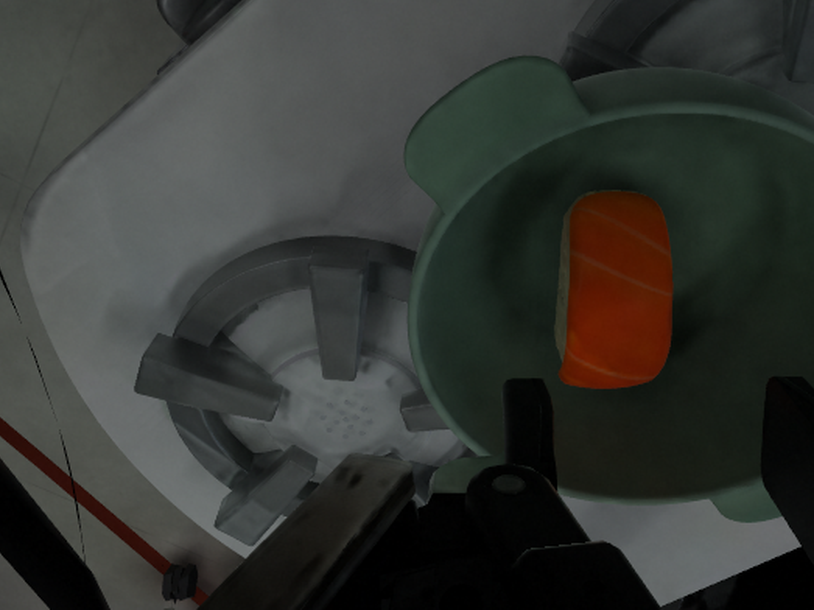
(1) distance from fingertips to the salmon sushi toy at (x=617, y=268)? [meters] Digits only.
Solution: 0.061
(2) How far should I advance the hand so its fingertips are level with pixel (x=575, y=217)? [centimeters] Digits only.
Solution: 6.7
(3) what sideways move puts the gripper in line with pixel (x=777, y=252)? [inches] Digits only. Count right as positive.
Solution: 2.0
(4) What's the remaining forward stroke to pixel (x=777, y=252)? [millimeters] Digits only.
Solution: 89
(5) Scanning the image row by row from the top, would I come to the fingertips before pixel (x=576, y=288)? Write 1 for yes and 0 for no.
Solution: 0
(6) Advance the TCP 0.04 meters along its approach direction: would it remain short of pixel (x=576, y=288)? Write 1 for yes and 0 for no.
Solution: 1
